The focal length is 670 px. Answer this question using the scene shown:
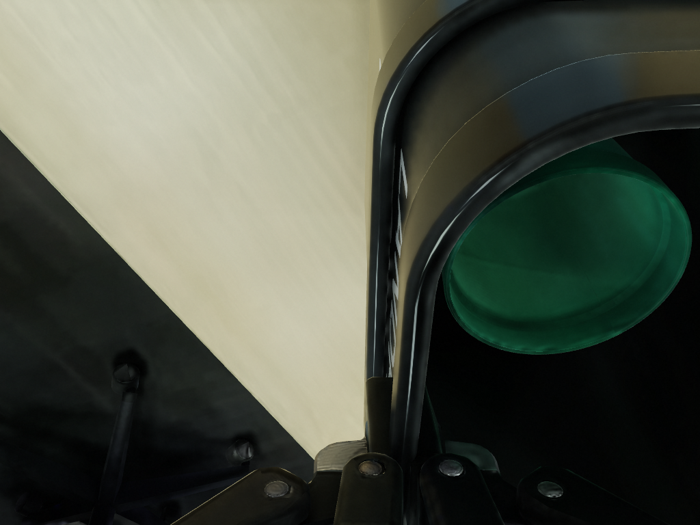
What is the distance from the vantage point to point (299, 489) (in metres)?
0.124

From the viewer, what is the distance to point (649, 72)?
94 mm

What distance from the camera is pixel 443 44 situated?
0.455ft

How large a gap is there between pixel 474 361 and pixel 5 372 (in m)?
1.549

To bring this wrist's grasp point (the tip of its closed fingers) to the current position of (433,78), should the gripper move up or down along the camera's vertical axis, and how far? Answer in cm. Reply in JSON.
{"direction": "up", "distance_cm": 7.7}

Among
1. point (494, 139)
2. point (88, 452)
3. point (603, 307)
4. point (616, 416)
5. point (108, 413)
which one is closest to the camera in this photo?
point (494, 139)

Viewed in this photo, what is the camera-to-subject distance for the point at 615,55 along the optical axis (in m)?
0.100

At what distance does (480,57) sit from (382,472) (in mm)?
82

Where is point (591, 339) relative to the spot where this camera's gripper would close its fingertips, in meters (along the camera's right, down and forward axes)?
(0.070, -0.013, 0.050)

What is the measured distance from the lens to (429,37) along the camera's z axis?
0.137m

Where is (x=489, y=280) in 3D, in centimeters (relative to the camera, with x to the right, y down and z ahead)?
(5.1, 0.7, 24.5)

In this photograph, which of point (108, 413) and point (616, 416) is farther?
point (108, 413)

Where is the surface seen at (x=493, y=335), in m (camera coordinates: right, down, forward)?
(0.049, 0.025, 0.227)

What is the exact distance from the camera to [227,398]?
1.654 m

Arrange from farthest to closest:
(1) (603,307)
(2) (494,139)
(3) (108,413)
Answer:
1. (3) (108,413)
2. (1) (603,307)
3. (2) (494,139)

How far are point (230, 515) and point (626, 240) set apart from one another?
17.2 cm

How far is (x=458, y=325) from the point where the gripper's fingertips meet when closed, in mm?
137

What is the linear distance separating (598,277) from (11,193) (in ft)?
4.035

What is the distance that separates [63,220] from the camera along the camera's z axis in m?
1.276

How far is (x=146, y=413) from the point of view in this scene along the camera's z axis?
5.525 ft

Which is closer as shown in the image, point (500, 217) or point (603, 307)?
point (603, 307)

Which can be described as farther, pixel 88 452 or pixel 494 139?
pixel 88 452

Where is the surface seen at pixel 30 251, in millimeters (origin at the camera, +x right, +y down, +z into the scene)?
(-636, -21, 1324)

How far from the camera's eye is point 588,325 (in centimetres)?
23.1

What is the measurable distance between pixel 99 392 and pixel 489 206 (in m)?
1.608

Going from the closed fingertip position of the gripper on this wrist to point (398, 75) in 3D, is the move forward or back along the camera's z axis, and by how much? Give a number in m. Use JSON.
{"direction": "back", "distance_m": 0.034}

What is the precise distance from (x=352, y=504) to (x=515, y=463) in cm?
15.3
